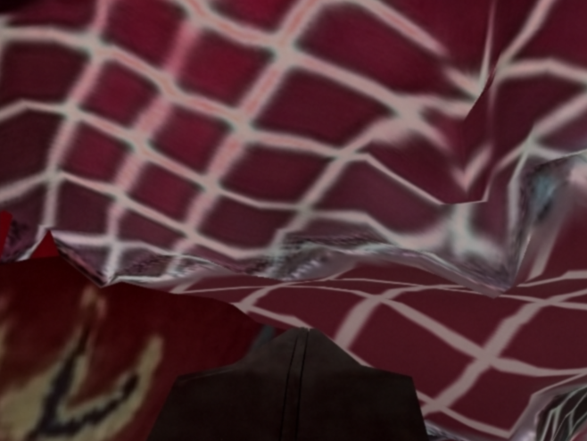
Work out how far point x=194, y=71 is from the camera's viewpoint.
Answer:
approx. 4.1 inches
Distance of point x=274, y=313 from the lens?
Answer:
approx. 7.2 inches
I wonder if point x=562, y=362 is further away from the camera than point x=39, y=45.
Answer:
yes
Work out which of point x=312, y=379 and point x=57, y=231 is closer to the camera.
Answer:
point x=312, y=379
Not the pixel distance, the real one: how far is point x=274, y=313 from point x=312, y=379?
Answer:
approx. 4.2 inches
How far does the camera sit from point x=128, y=221?
Answer:
approx. 5.3 inches
